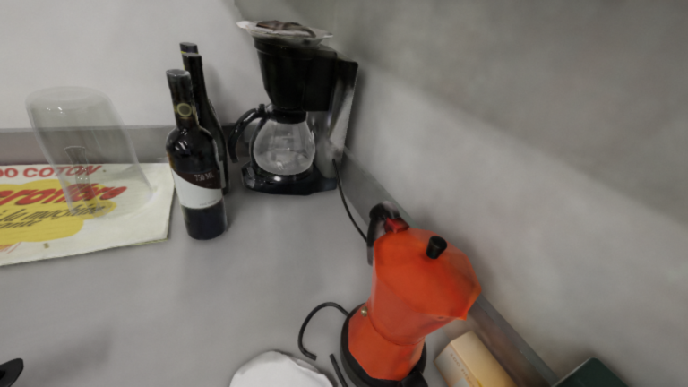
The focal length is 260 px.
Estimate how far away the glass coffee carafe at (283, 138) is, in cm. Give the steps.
Physical size ≈ 19.4 cm
Opposite edges: (230, 132), (314, 143)
Apparent size = √((314 - 230)² + (143 - 132)²) = 85 px
Distance = focal length · physical size / apparent size = 260 · 19.4 / 85 = 59.3 cm
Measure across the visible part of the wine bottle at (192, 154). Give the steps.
Physical size ≈ 29.8 cm
Opposite edges: (170, 69), (214, 238)
Apparent size = √((214 - 170)² + (238 - 69)²) = 175 px
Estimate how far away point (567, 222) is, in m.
0.28
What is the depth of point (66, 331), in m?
0.36
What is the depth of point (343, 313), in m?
0.44
